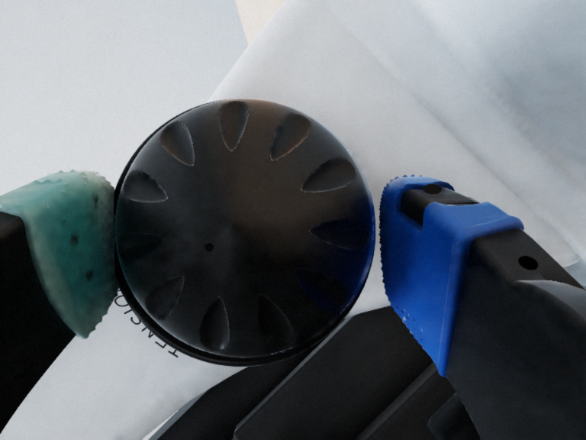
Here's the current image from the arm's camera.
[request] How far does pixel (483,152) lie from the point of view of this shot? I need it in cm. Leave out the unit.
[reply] 16.3
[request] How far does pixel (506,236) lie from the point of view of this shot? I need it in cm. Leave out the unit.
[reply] 8.8
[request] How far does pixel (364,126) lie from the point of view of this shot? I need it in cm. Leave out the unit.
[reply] 16.4
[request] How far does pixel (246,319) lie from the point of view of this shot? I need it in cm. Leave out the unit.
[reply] 9.8
